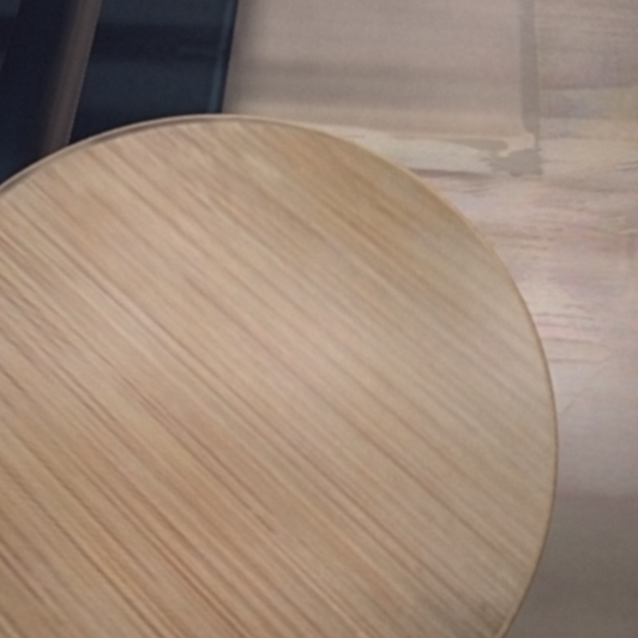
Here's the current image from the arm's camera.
Operator: So how far away from us is pixel 545,72 in this picture?
a. 28.3 centimeters b. 14.2 centimeters c. 56.4 centimeters
Robot: a
Operator: So how far away from us is pixel 292,535 in this picture?
a. 6.7 centimeters b. 3.1 centimeters
Robot: a
Operator: So how far away from us is pixel 313,397 in this picture?
a. 3.5 centimeters b. 7.2 centimeters
Robot: b
